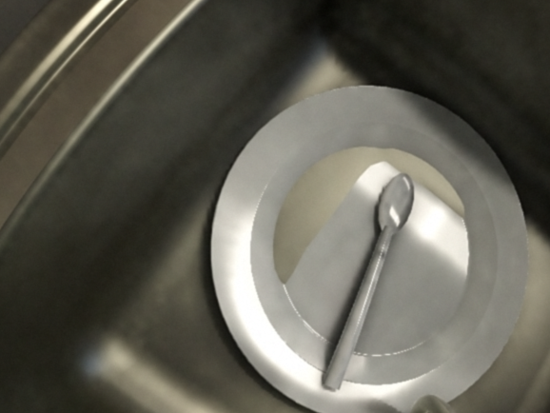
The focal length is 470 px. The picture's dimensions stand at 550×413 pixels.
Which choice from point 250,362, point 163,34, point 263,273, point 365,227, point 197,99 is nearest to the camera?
point 163,34

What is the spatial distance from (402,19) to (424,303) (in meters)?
0.219

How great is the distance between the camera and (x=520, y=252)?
1.089 ft

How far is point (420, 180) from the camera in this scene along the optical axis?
346 millimetres

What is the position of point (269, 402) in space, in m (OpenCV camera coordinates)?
(-0.004, 0.135, 0.305)

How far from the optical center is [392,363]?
31.8cm

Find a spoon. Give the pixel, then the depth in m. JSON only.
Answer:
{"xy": [393, 199], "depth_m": 0.334}

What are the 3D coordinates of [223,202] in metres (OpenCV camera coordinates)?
(-0.034, -0.003, 0.309)

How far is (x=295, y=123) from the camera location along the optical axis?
0.326m

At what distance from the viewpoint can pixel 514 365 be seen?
331mm

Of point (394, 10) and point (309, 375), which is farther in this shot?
point (394, 10)

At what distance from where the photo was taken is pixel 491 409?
32.2cm

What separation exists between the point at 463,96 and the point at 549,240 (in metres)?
0.143

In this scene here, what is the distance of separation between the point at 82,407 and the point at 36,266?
125 mm

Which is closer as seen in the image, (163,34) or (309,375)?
(163,34)

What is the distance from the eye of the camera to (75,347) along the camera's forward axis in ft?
0.891

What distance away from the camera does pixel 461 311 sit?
33.2cm

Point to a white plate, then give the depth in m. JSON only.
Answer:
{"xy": [479, 291], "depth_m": 0.333}

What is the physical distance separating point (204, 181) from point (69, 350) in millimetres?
142
